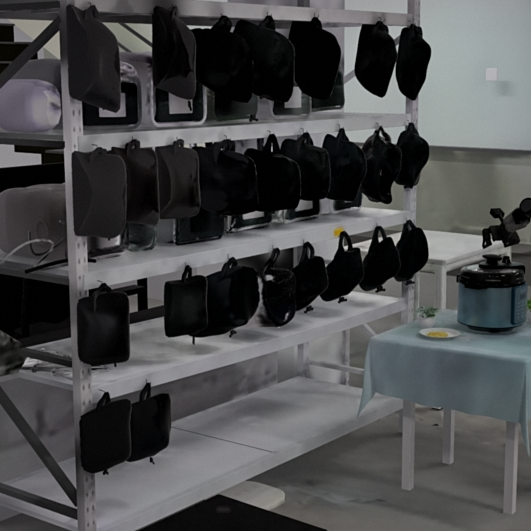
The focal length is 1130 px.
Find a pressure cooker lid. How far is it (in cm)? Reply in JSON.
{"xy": [507, 271], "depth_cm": 429.0}
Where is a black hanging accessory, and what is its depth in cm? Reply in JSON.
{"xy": [107, 418], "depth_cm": 351.7}
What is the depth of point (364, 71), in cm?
456.0
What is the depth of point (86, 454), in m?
3.505
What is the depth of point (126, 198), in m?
3.440
